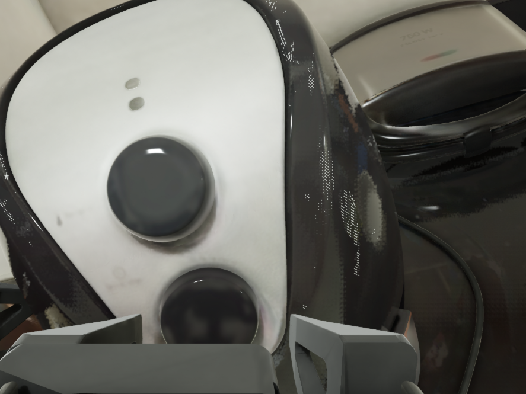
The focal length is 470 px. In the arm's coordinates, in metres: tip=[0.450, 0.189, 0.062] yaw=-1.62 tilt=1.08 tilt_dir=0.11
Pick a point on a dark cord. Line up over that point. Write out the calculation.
Dark cord: at (474, 345)
Going straight down, the gripper lands at: (220, 337)
Gap right in the picture ≈ 0.154 m
Gap up in the picture ≈ 0.099 m
Picture right, in the arm's axes = (cos(yaw), sin(yaw)) = (cos(-1.62), sin(-1.62)) = (-0.049, -0.999)
Picture up, in the arm's axes = (-sin(yaw), cos(yaw)) = (0.999, -0.049)
Move = gap right × picture right + gap up × picture up = 0.154 × (-0.049, -0.999) + 0.099 × (0.999, -0.049) = (0.091, -0.159) m
Target = tip + move = (0.450, 0.189) + (0.091, -0.159) = (0.541, 0.030) m
Length of the move = √(0.091² + (-0.159)²) = 0.183 m
Lined up before the move (within 0.02 m)? 0.183 ≥ 0.02, so no
